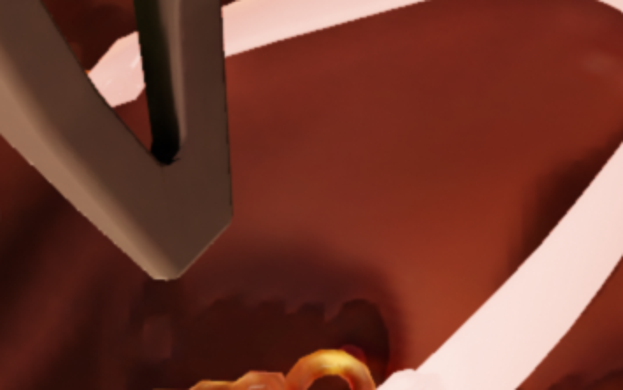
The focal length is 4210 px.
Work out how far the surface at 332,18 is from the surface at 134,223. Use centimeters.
roughly 31.8 centimetres

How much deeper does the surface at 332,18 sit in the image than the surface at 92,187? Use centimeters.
roughly 32.1 centimetres

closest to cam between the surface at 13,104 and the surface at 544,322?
the surface at 13,104

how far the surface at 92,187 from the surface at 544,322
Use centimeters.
roughly 22.4 centimetres

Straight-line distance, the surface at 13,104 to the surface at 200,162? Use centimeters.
roughly 3.7 centimetres

